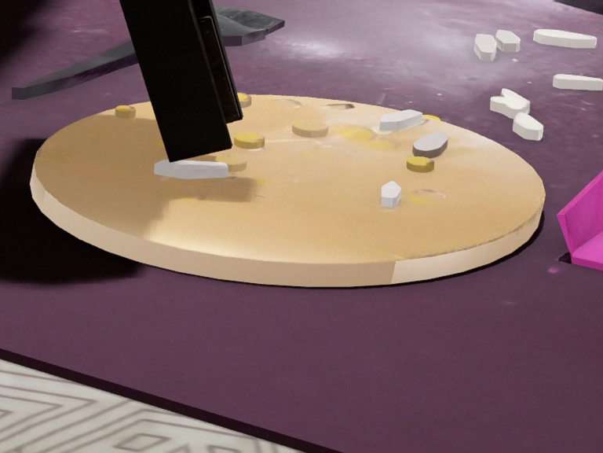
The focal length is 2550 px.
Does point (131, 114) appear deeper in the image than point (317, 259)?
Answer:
Yes.
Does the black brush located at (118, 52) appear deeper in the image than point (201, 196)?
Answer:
Yes.
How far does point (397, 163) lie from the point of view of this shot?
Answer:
About 1069 mm.
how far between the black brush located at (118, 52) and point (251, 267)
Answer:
About 283 mm.
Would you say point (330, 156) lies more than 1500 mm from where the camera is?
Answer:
No.
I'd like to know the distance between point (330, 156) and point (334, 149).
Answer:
About 9 mm.
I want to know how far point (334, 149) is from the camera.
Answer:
About 1082 mm.
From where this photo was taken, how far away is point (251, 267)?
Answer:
About 958 mm.
